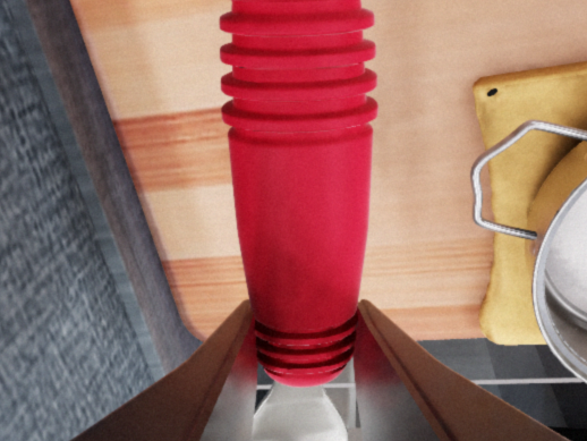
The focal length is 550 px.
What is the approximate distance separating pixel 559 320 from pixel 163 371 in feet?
0.520

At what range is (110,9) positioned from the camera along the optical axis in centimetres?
18.9

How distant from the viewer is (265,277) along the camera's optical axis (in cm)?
9.2

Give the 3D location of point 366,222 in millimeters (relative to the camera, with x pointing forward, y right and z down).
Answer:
(91, 12, 0)

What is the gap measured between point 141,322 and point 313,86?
0.170m

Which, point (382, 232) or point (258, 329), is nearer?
point (258, 329)

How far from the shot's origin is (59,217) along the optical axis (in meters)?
0.184

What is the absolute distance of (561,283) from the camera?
20.3 cm

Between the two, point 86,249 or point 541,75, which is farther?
point 86,249

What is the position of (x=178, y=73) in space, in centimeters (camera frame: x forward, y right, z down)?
(19.6, -4.2, -5.3)

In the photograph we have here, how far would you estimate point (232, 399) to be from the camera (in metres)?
0.075

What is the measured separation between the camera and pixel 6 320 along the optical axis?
156mm

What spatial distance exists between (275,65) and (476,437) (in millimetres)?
52

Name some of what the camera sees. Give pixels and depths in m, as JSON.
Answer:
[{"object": "utensil", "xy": [318, 94], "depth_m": 0.077}, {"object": "silver metal pot", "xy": [585, 286], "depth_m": 0.203}]

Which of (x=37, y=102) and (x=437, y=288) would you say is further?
(x=437, y=288)

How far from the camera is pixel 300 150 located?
80 mm

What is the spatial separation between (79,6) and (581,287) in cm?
20.8

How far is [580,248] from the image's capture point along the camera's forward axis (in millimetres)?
197
